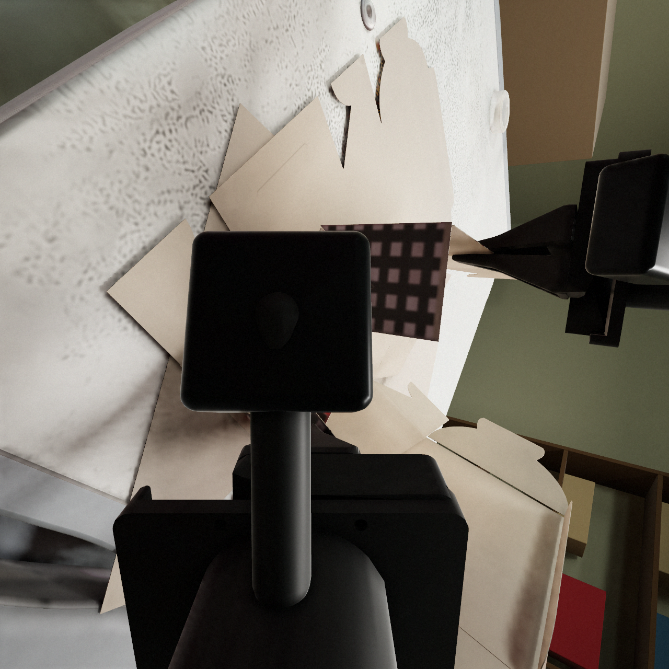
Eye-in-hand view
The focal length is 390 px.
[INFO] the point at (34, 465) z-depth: 17.2 cm
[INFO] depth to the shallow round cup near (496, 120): 64.1 cm
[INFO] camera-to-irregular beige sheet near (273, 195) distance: 26.2 cm
